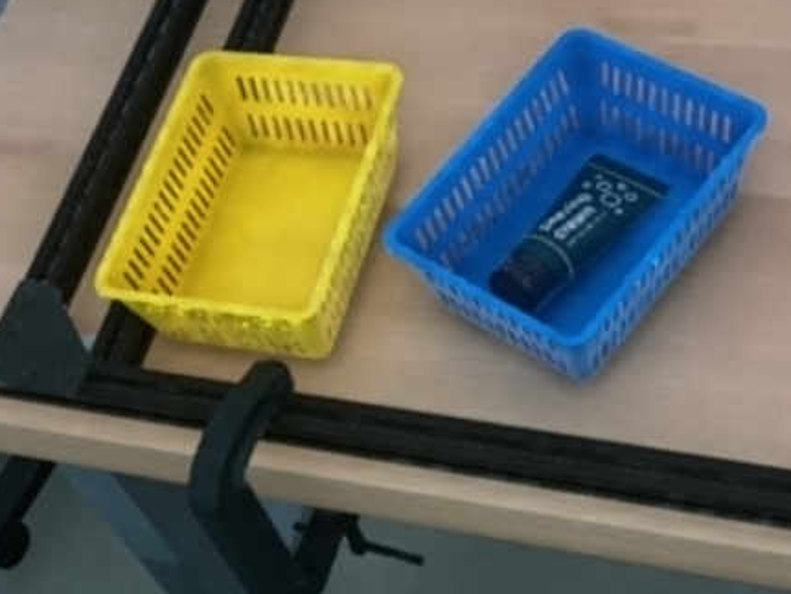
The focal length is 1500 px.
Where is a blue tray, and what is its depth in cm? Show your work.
Pixel: (607, 306)
Edge pixels: (474, 321), (680, 68)
Size in pixels = √((680 − 474)² + (321 − 68)²) = 326 px
Physical size ≈ 15.3 cm
Distance from the camera = focal length × physical size ÷ size in pixels = 1500 × 15.3 ÷ 326 = 70.4 cm
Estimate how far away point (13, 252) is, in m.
0.804
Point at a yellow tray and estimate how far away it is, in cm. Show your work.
Pixel: (317, 205)
Edge pixels: (203, 341), (303, 57)
Size in pixels = √((303 − 203)² + (341 − 57)²) = 301 px
Physical size ≈ 15.3 cm
Distance from the camera = focal length × physical size ÷ size in pixels = 1500 × 15.3 ÷ 301 = 76.2 cm
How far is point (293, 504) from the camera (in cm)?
127.2
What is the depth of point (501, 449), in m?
0.662
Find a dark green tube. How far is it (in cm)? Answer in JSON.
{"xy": [602, 192], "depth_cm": 73.2}
